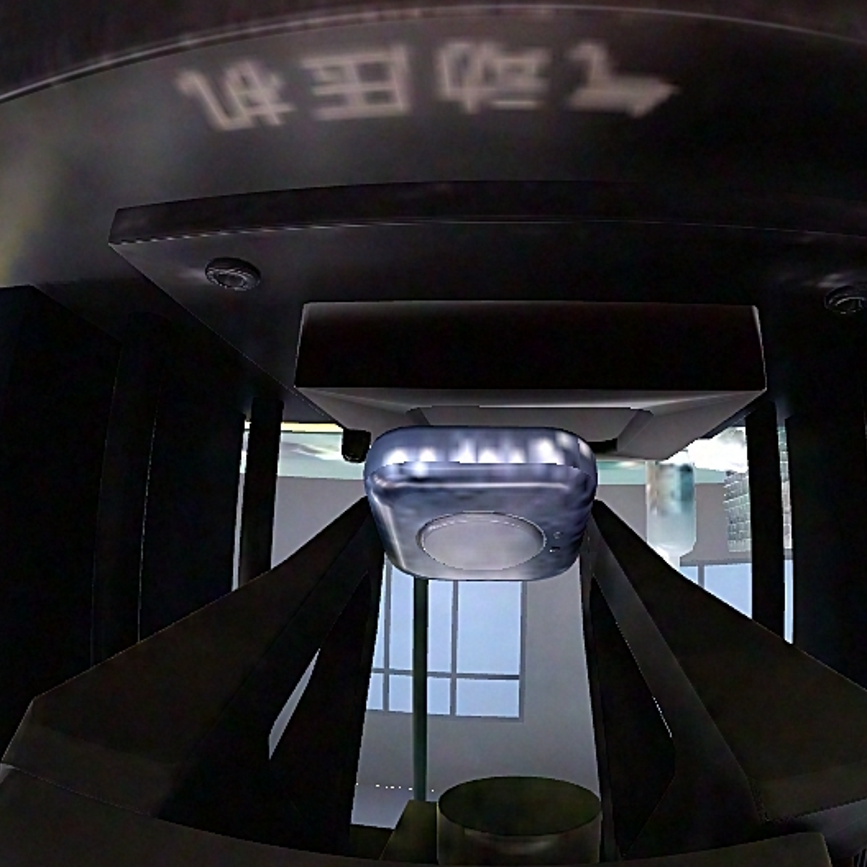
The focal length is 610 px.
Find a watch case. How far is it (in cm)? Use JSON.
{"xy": [518, 483], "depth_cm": 9.2}
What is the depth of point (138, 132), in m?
0.063
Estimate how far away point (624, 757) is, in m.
0.082
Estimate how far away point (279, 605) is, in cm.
6.6
